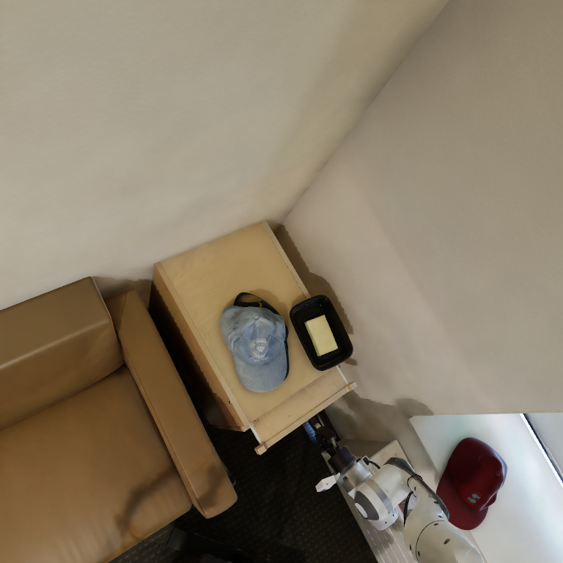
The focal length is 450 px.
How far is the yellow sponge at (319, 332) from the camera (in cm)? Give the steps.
Real size ~ 11.6 cm
Edges: (313, 318), (328, 352)
Size in pixels = sqrt((328 - 313)**2 + (352 - 318)**2) = 37 px
Depth = focal length * real size / size in pixels = 450 * 11.6 / 37 = 141.1 cm
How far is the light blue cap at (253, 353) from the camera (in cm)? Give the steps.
Real size ~ 24.9 cm
Edges: (252, 307), (254, 392)
Size in pixels = sqrt((254 - 252)**2 + (392 - 307)**2) = 85 px
Depth = focal length * real size / size in pixels = 450 * 24.9 / 85 = 131.8 cm
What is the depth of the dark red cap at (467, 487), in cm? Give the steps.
Real size ~ 25.8 cm
Edges: (450, 522), (489, 445)
Size in pixels = sqrt((489 - 450)**2 + (522 - 445)**2) = 86 px
Depth = focal length * real size / size in pixels = 450 * 25.8 / 86 = 135.0 cm
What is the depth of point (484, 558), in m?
1.373
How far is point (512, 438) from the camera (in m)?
1.518
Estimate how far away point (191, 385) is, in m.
1.834
